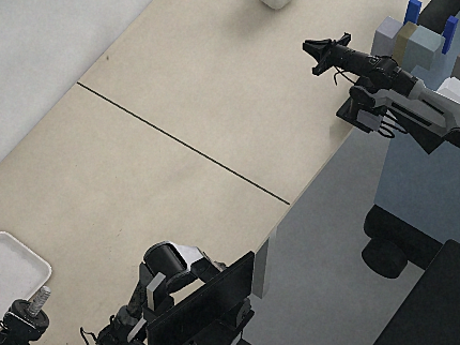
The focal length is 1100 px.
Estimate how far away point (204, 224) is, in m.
2.837
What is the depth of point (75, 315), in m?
2.722
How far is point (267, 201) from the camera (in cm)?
286.4
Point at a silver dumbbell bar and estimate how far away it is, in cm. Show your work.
Pixel: (40, 303)
Edges: (29, 314), (48, 287)
Apparent size = √((48 - 29)² + (314 - 287)²) = 33 px
True size ≈ 7.3 cm
Depth = focal length · true size / apparent size = 1100 · 7.3 / 33 = 243.3 cm
